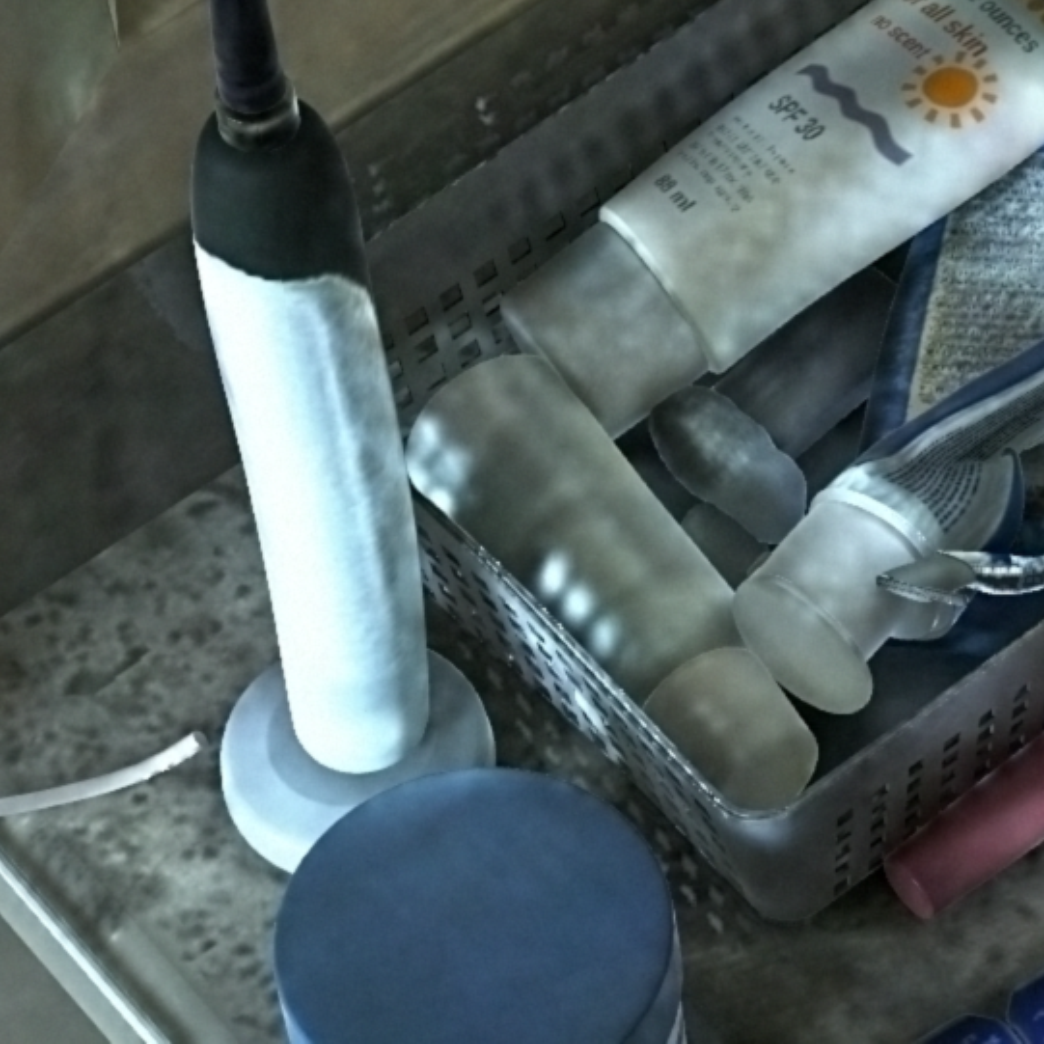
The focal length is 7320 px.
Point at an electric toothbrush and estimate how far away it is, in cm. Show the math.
Position in the image: (356, 493)
Opposite edges: (239, 451), (399, 420)
Size in pixels = sqrt((399 - 239)^2 + (451 - 420)^2) = 163 px
Actual size ≈ 2.8 cm
Depth = focal length * actual size / size in pixels = 7320 * 2.8 / 163 = 125.7 cm
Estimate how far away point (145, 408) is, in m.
1.379
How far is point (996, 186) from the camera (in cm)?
139.6
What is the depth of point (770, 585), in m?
1.326
